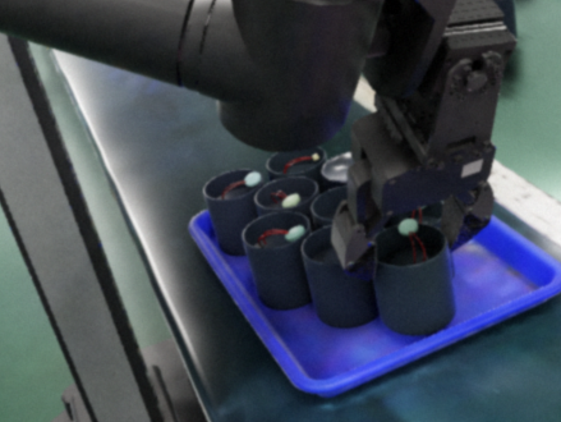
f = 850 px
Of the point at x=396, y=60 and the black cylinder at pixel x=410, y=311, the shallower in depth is the point at x=396, y=60.
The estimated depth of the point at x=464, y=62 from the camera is 18 in.
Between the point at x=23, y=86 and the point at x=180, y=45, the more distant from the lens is the point at x=23, y=86.
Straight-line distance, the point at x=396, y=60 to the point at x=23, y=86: 24 in.
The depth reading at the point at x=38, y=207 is 40 in.
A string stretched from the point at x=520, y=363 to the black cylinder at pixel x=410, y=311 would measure 4 in.
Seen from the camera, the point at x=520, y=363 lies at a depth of 26 in.
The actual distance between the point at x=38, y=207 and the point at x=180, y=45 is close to 25 in.
